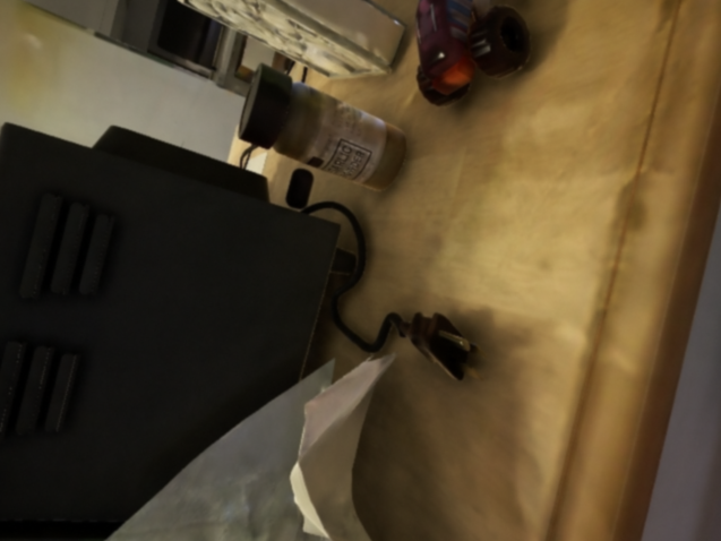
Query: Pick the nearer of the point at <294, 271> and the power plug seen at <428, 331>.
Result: power plug seen at <428, 331>
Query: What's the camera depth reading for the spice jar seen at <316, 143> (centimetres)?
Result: 23.5
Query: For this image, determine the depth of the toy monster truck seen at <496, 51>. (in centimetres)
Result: 17.2
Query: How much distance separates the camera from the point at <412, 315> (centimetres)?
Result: 21.7
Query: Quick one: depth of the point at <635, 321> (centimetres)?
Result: 12.4
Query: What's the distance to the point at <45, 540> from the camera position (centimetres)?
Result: 21.1
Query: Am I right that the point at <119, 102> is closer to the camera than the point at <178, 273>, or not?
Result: no
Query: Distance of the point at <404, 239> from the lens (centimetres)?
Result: 24.0
